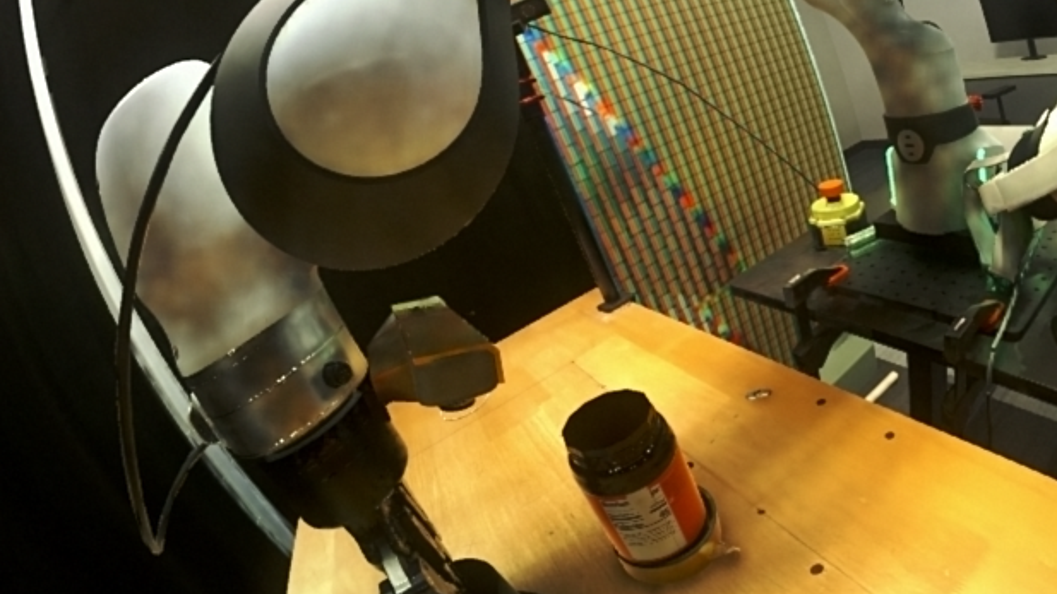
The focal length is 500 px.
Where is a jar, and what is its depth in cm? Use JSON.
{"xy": [621, 468], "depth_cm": 27.4}
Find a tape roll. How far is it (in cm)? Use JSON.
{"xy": [684, 572], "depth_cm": 29.9}
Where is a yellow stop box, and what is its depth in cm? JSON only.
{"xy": [840, 209], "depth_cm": 66.3}
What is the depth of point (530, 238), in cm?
100.7
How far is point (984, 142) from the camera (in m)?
0.450
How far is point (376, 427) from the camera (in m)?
0.222
